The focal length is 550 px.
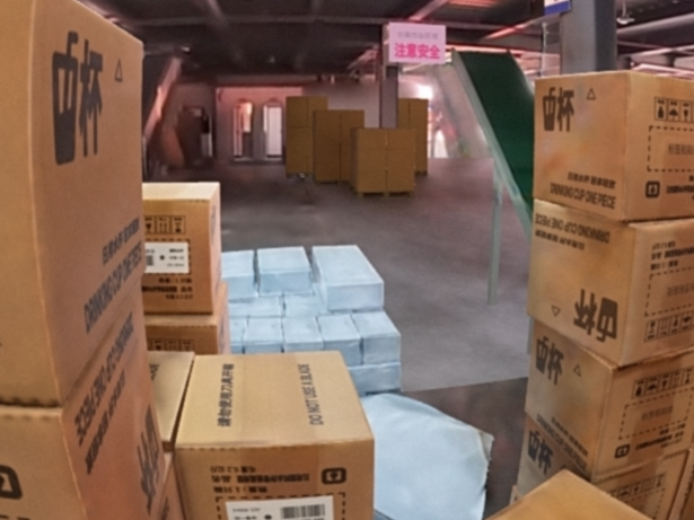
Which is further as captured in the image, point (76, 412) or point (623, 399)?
point (623, 399)

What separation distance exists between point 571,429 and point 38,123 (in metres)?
0.507

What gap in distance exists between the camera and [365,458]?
1.133ft

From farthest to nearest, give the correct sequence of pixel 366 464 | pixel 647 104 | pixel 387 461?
1. pixel 387 461
2. pixel 647 104
3. pixel 366 464

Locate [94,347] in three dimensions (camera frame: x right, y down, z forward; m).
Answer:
(-0.090, 0.033, 0.180)

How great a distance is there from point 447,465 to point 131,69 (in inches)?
29.97

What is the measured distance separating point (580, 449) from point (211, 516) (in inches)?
13.26

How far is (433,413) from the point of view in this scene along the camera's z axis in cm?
97.5

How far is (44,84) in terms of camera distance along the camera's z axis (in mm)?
129

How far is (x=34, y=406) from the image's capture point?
0.142 metres

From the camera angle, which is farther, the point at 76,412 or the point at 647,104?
the point at 647,104

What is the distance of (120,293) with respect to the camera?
0.726ft

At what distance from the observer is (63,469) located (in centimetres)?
14.5

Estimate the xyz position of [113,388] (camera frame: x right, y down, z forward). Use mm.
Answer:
(-95, 53, 205)

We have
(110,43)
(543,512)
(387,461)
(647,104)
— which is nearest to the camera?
(110,43)

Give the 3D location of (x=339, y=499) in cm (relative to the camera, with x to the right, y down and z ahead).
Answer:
(-0.7, 16.5, 35.1)

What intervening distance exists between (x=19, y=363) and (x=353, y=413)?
267mm

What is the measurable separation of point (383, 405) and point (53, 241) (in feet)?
3.049

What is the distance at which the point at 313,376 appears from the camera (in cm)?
42.9

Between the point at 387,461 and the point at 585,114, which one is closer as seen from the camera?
the point at 585,114

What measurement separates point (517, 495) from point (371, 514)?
342 millimetres

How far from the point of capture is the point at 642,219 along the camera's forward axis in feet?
1.296

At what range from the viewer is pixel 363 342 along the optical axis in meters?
2.080
